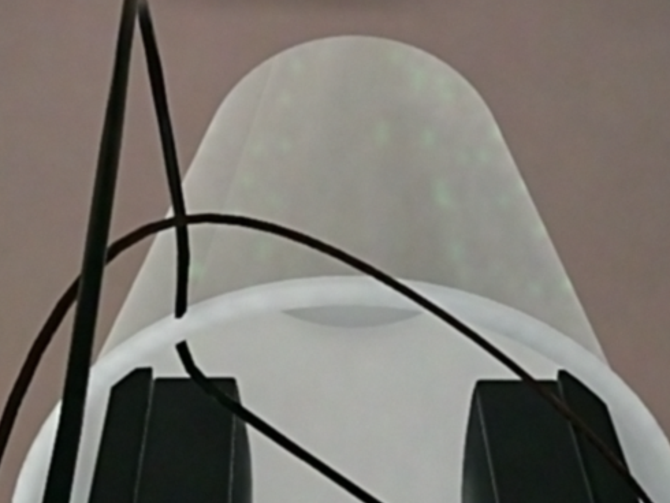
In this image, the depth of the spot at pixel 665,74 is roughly 35.3 cm.
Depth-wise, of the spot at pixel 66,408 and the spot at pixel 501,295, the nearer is the spot at pixel 66,408.
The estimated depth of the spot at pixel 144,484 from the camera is 17.0 cm.
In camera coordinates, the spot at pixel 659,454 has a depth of 16.5 cm.
